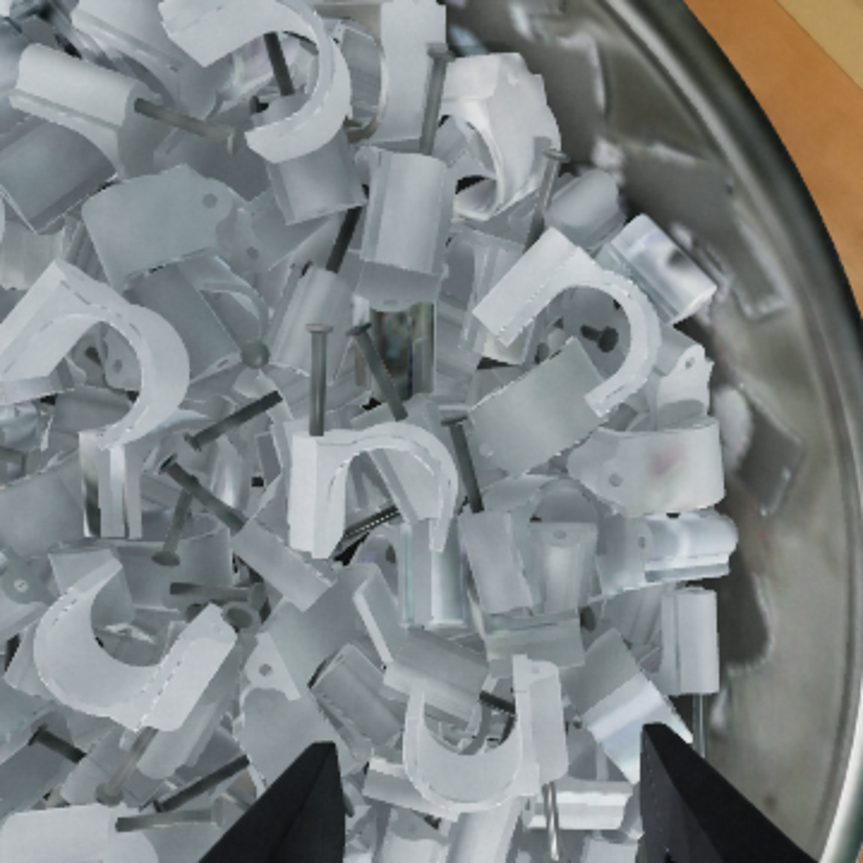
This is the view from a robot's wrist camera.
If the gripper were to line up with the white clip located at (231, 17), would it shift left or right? Left.
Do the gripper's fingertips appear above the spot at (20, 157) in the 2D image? No.
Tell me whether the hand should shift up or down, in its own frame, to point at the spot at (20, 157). Up.
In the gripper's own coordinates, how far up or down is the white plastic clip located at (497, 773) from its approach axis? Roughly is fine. 1 cm down.
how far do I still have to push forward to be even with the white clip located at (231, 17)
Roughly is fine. 3 cm.
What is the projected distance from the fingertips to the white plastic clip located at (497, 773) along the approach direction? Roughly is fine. 1 cm.
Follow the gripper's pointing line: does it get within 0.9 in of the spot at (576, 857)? No.
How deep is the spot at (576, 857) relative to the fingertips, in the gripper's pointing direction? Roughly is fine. 2 cm.
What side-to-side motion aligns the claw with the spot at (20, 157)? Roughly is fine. 6 cm left.
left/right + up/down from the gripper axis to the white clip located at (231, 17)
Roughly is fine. 3 cm left / 9 cm up.
